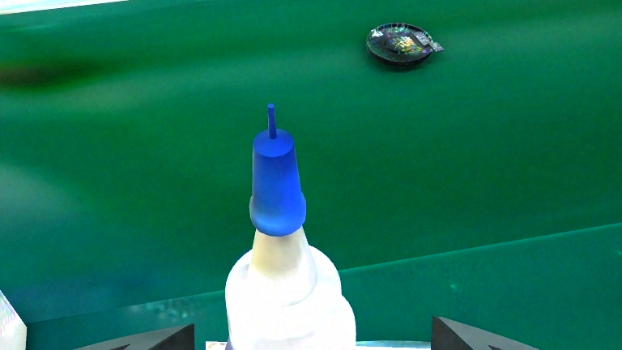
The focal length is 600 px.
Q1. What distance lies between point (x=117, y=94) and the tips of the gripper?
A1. 27.8 centimetres

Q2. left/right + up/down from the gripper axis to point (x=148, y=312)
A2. 7.2 centimetres left and 5.0 centimetres down

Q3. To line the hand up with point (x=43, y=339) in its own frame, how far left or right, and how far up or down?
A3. 11.4 centimetres left and 5.8 centimetres down

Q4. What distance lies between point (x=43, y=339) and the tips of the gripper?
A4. 17.4 centimetres

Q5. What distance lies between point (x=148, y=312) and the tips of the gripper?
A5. 15.6 centimetres

